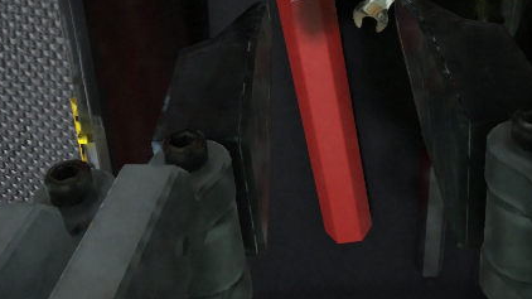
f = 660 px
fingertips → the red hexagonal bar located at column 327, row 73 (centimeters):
15.8
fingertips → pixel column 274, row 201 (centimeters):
23.8
